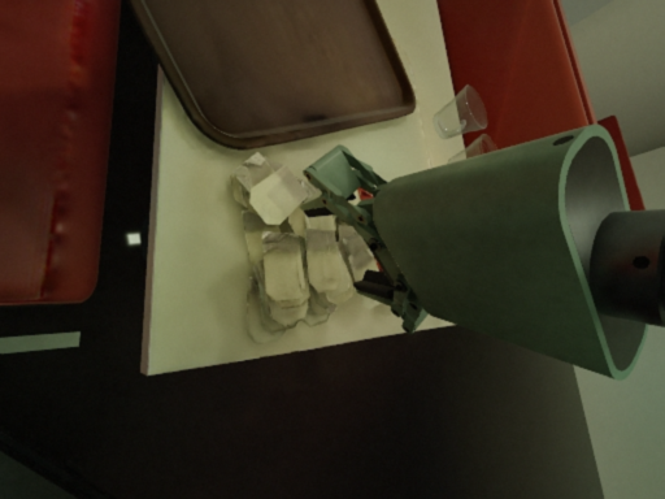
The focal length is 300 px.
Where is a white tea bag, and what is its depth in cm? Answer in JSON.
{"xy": [277, 196], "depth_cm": 27.8}
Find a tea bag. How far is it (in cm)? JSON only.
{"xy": [276, 329], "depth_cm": 27.6}
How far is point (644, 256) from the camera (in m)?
0.087
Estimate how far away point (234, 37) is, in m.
0.325
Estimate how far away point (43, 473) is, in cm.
51.3
